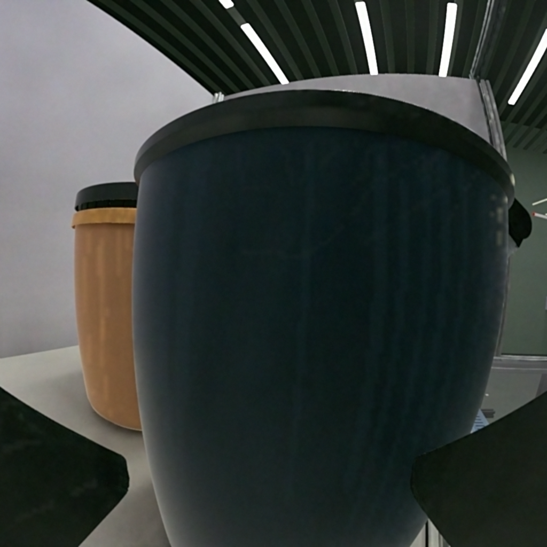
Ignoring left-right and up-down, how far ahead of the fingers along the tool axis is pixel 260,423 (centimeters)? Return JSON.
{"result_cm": 1.0}
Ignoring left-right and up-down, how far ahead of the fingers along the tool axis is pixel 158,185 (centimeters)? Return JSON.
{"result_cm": 2.6}
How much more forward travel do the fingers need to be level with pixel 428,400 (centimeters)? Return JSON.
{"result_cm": 0.7}
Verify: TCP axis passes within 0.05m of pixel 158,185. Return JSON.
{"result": false}
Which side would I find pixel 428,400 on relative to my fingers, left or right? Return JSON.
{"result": "right"}
